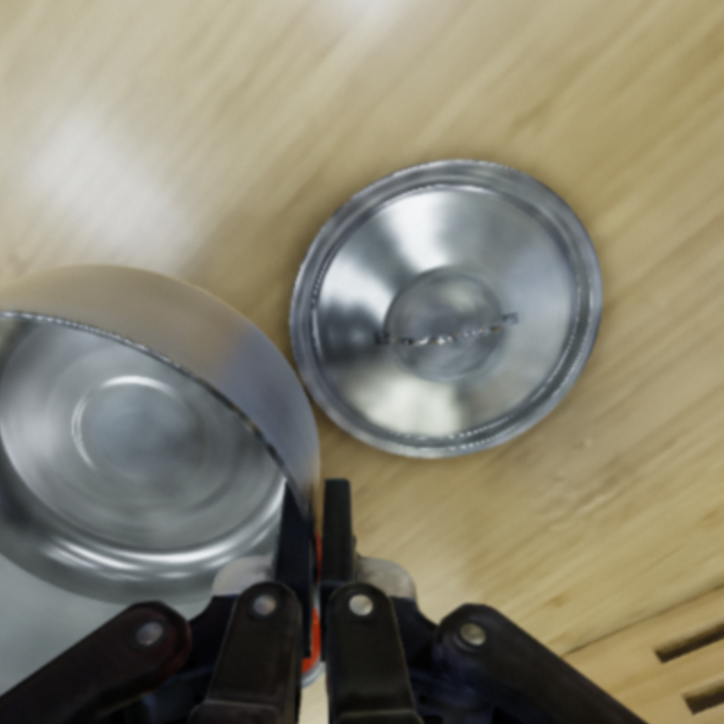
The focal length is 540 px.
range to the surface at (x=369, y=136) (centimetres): 19.4
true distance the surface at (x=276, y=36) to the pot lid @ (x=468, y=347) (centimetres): 13.0
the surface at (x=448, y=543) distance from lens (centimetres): 26.5
